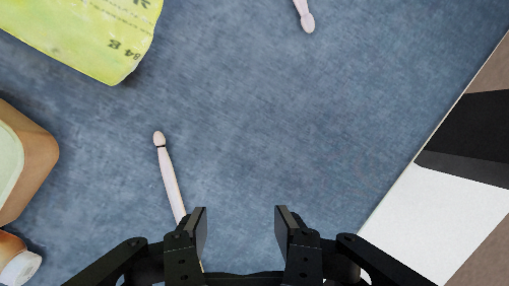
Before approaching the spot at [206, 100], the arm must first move 1.6 inches left and 3.6 inches up.
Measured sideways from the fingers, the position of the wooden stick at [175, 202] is 3.2 inches left.
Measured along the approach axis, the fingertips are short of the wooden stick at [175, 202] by 5.2 inches.
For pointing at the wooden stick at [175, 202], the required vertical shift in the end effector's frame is down.
